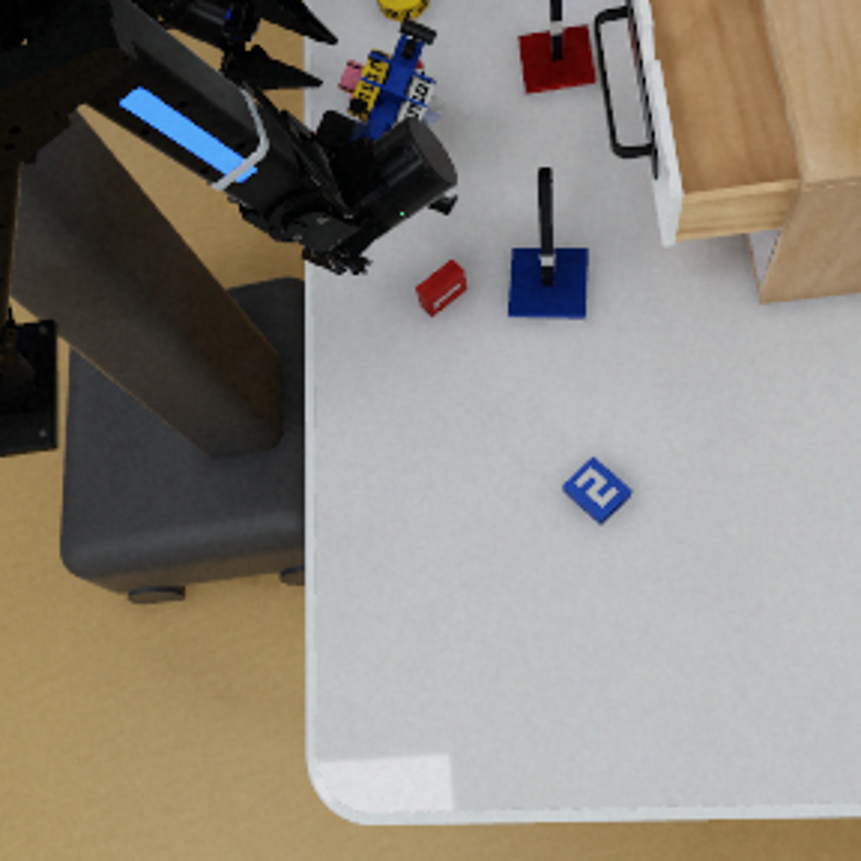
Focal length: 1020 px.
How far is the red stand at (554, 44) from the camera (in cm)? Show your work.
Real size ≈ 8.1 cm
Opposite edges: (550, 13), (560, 89)
Size in pixels = sqrt((560 - 550)^2 + (89 - 13)^2) = 77 px
Depth = focal length * real size / size in pixels = 1020 * 8.1 / 77 = 107.3 cm
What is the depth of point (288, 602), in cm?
174.6
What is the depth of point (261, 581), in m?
1.769
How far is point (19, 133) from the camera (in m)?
0.554
